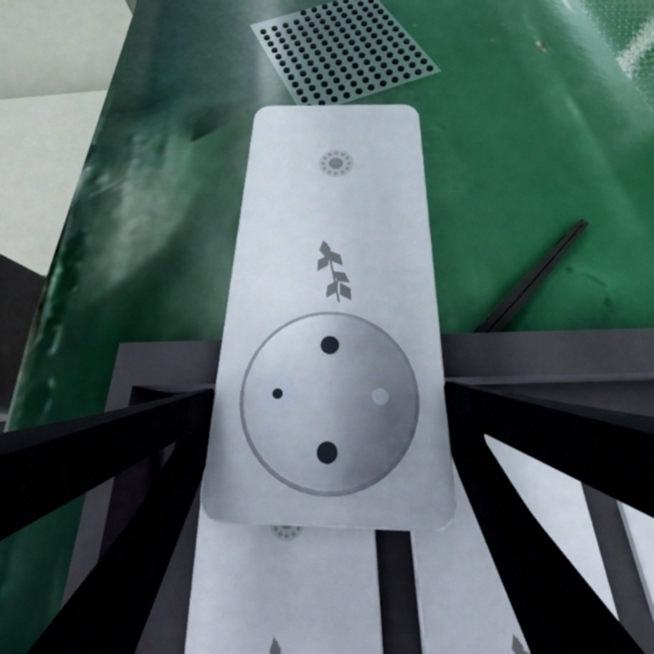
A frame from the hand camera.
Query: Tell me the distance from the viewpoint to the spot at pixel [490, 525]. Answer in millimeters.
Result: 64
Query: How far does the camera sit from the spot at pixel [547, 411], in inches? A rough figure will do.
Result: 2
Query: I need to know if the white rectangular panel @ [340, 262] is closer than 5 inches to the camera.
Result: Yes.
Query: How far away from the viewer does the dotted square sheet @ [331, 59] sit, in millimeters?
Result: 227
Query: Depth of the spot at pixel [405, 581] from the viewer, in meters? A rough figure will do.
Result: 0.11
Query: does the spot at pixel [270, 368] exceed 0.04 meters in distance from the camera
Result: Yes.
